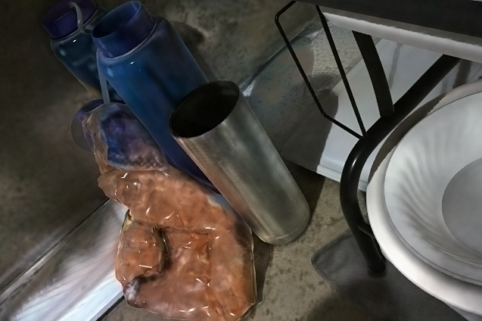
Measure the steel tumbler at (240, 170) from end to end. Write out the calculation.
Real size ~ 19.7 cm
Edges: (192, 90), (284, 243)
Size in the image = sqrt((284 - 192)**2 + (243 - 90)**2) = 179 px
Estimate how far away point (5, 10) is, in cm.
59.6
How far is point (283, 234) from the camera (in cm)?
53.0
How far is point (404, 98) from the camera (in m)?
0.394
